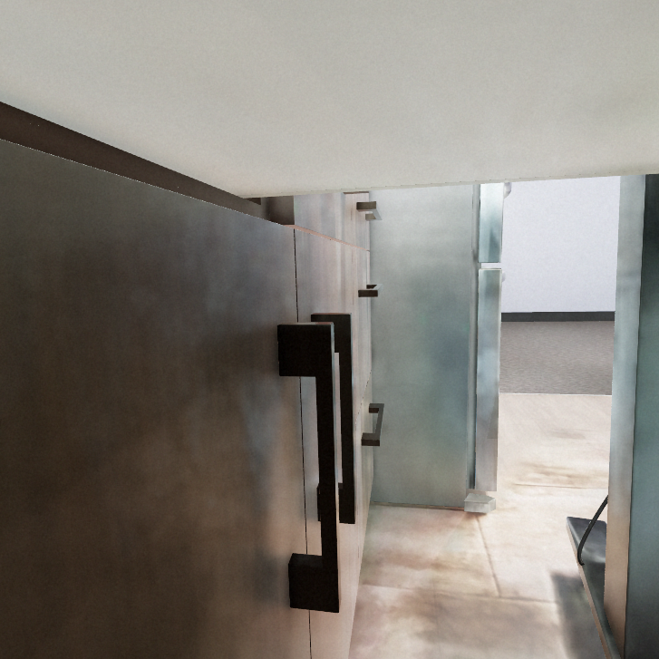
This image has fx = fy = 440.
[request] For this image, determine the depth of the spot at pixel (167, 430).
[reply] Relative to the camera, the spot at pixel (167, 430) sits at a depth of 15.0 cm.
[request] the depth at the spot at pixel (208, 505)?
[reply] In camera coordinates, the spot at pixel (208, 505) has a depth of 18.3 cm.
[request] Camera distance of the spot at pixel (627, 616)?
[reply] The spot at pixel (627, 616) appears at a camera distance of 57.0 cm.
